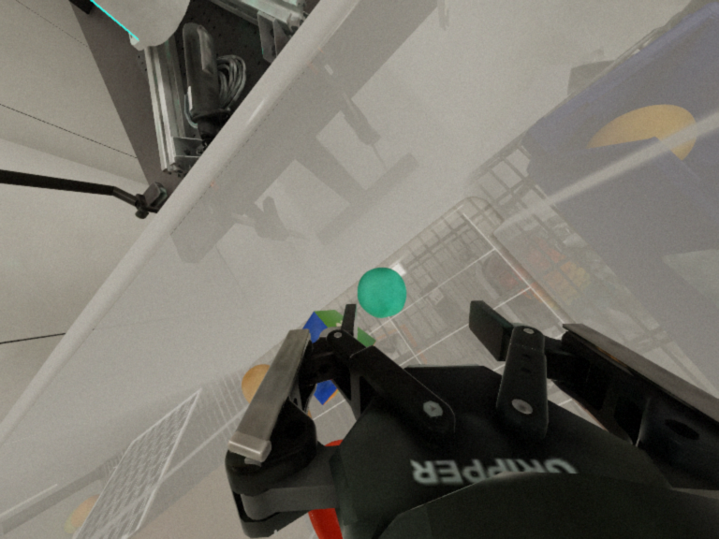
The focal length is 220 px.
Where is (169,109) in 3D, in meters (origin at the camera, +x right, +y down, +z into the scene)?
(-0.339, -0.287, 0.388)

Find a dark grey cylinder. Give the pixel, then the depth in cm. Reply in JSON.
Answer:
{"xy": [206, 61], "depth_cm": 33.0}

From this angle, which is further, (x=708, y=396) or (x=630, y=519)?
(x=708, y=396)

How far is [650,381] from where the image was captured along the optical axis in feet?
0.232

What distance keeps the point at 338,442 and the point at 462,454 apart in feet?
0.924

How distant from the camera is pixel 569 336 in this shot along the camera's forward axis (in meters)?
0.100

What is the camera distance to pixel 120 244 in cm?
100.4

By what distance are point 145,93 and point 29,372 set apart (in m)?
0.845

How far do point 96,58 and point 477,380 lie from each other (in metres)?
1.107

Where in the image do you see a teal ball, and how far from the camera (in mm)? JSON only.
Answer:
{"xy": [386, 288], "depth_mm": 258}

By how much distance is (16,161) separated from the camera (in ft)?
2.871

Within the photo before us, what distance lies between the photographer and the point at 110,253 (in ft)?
3.132

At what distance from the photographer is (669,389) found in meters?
0.066

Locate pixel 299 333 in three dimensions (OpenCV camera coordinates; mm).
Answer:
(-29, 31, 105)

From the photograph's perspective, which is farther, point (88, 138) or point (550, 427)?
point (88, 138)

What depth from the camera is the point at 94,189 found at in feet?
1.350

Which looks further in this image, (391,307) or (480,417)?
(391,307)

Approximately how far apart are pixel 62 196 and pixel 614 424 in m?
1.654

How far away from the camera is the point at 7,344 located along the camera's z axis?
618 millimetres
